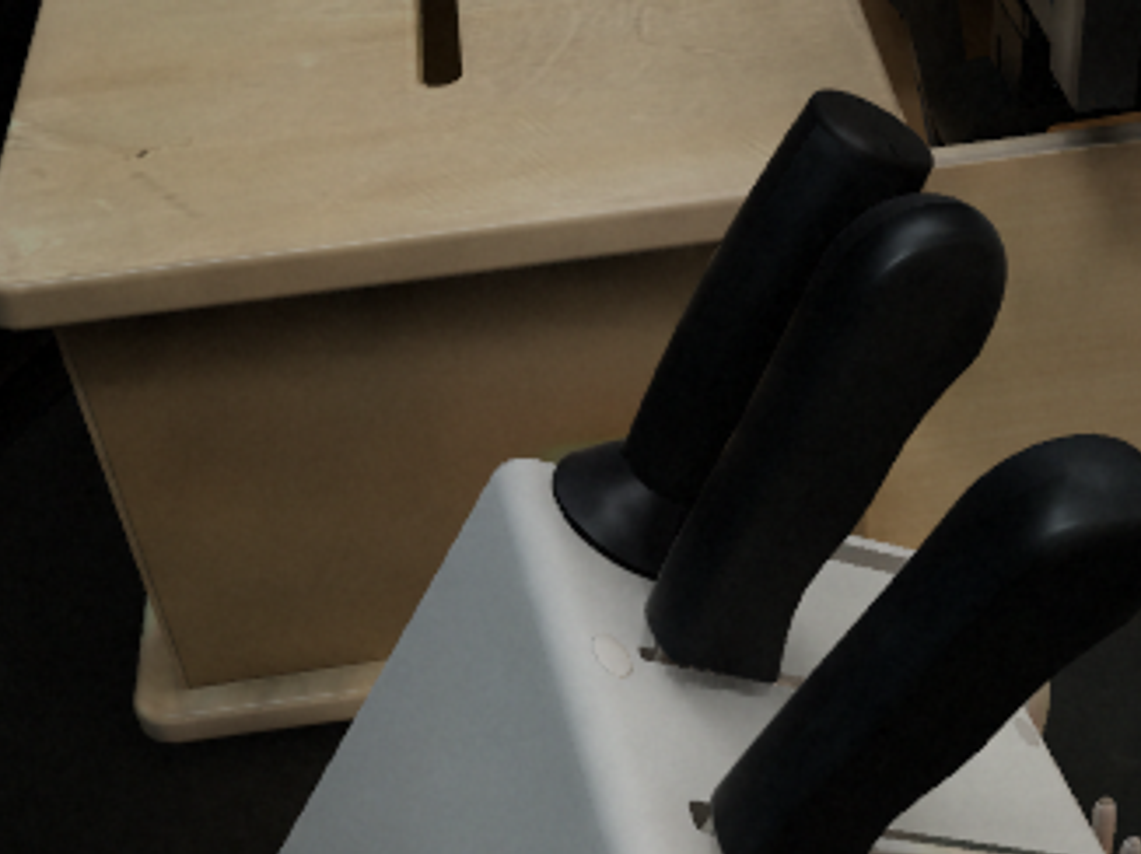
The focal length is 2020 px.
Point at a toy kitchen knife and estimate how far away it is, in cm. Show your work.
Pixel: (918, 292)
Edge pixels: (710, 671), (955, 199)
Size in the image = sqrt((955 - 710)^2 + (671 - 199)^2) = 532 px
Real size ≈ 5.5 cm
Depth = focal length * real size / size in the image = 2020 * 5.5 / 532 = 20.9 cm
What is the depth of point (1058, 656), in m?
0.18
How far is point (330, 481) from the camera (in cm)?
35.4
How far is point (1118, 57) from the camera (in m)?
0.31
